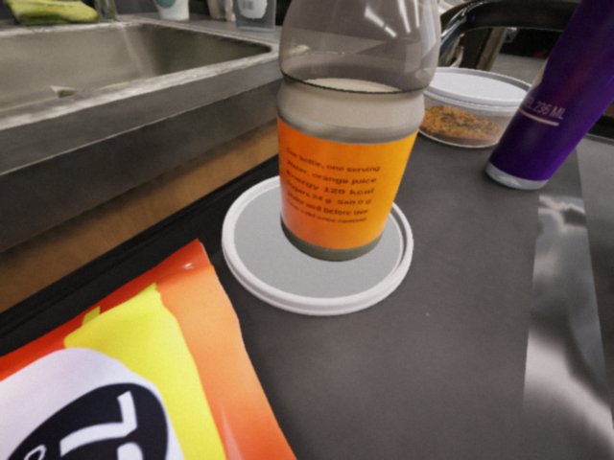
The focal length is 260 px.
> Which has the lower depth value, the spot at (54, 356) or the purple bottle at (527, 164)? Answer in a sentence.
Of the purple bottle at (527, 164) and the spot at (54, 356), the one nearer the lens is the spot at (54, 356).
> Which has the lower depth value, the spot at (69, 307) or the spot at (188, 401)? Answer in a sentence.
Of the spot at (188, 401) and the spot at (69, 307), the one nearer the lens is the spot at (188, 401).
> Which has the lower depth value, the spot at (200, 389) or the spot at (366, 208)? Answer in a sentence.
Of the spot at (366, 208) and the spot at (200, 389), the one nearer the lens is the spot at (200, 389).
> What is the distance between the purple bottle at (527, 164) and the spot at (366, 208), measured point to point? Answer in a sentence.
The 3D distance between the purple bottle at (527, 164) and the spot at (366, 208) comes to 0.173 metres.
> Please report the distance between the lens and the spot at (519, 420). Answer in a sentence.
The spot at (519, 420) has a depth from the camera of 0.100 metres.
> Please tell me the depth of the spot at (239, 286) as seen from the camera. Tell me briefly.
The scene depth at the spot at (239, 286) is 0.138 metres.
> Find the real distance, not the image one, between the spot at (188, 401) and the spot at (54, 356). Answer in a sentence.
A string stretched from the spot at (188, 401) to the spot at (54, 356) would measure 0.045 metres.
